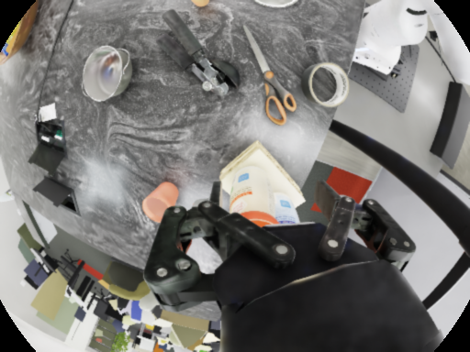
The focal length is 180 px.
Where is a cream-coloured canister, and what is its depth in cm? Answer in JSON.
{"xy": [257, 186], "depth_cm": 27.5}
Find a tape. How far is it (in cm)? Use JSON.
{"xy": [343, 77], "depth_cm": 26.8}
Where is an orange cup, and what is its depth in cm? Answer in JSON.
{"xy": [165, 200], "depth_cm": 37.5}
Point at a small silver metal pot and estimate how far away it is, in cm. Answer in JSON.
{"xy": [101, 65], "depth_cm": 29.9}
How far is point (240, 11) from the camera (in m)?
0.255
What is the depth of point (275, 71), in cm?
31.2
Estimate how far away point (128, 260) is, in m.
0.641
